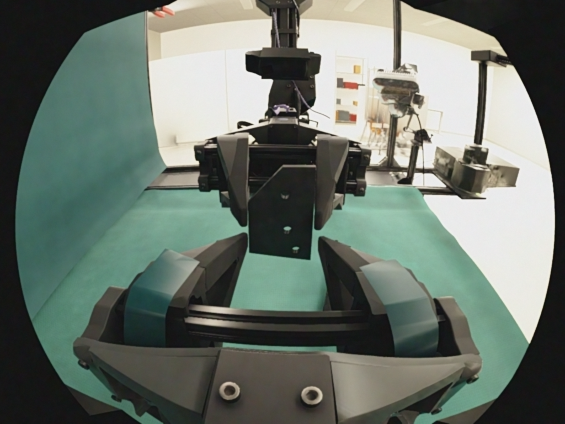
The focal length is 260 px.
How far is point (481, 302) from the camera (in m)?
0.273
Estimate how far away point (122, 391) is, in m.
0.060
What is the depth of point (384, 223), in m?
0.473
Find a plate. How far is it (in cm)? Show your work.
Position in the image: (291, 208)
Edge pixels: (247, 208), (313, 212)
Size in the image = √((313 - 247)² + (212 - 208)²) = 66 px
Actual size ≈ 3.7 cm
Distance = focal length × actual size / size in the image = 260 × 3.7 / 66 = 14.6 cm
